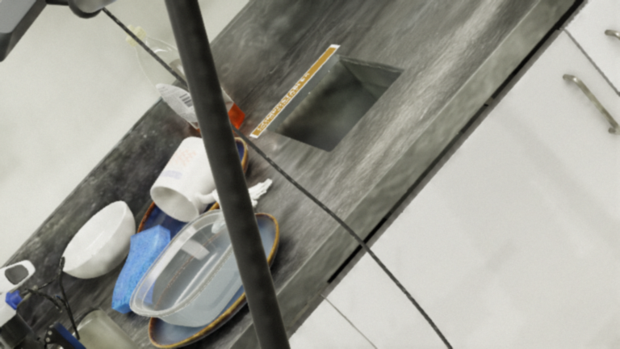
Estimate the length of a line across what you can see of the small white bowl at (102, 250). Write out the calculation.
Actual span ≈ 12.8 cm
Opposite edges: (71, 275), (132, 213)
Apparent span = √((132 - 71)² + (275 - 213)²) = 87 px
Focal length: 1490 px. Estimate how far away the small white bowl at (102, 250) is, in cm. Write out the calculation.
Distance = focal length · actual span / apparent span = 1490 · 12.8 / 87 = 219.2 cm
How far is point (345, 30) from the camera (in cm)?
227.6
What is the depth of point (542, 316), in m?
1.943
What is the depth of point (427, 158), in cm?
183.9
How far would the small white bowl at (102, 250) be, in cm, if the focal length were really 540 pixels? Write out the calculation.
Distance = focal length · actual span / apparent span = 540 · 12.8 / 87 = 79.4 cm
